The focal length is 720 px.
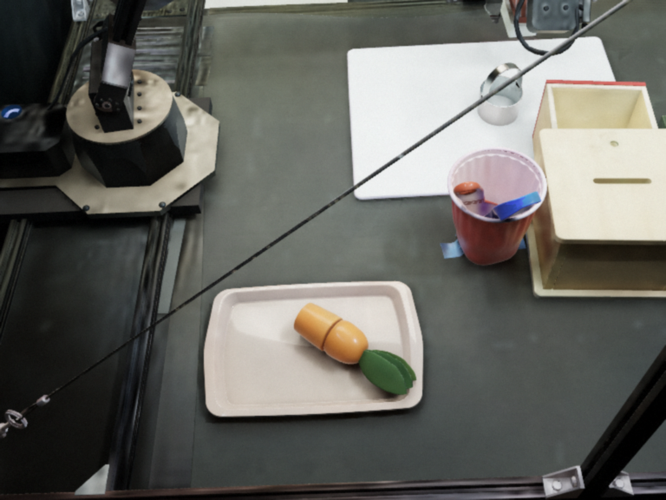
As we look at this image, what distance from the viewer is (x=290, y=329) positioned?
77.2 cm

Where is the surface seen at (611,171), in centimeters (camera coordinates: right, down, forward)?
(28.8, -8.1, 74.1)

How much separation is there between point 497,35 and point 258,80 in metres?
0.35

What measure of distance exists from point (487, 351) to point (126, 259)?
1.394 ft

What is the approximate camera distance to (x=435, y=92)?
38.22 inches

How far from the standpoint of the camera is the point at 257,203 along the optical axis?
87.9cm

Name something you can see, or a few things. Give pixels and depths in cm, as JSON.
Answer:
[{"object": "toy carrot", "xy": [386, 364], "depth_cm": 71.1}, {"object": "blue utensil", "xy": [500, 211], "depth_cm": 68.6}]

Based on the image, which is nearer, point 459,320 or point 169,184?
point 459,320

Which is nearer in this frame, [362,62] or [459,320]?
[459,320]

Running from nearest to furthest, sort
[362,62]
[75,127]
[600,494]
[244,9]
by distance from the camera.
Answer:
[600,494] < [75,127] < [362,62] < [244,9]

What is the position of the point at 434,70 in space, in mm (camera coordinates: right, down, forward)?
(142, -249, 996)

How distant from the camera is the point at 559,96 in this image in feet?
2.77

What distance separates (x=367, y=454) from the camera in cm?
69.2

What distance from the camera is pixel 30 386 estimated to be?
75.1 cm

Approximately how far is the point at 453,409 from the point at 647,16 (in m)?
0.69

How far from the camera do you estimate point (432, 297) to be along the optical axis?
0.79 m

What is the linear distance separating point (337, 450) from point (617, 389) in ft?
0.94

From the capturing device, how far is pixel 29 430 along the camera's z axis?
72.3cm
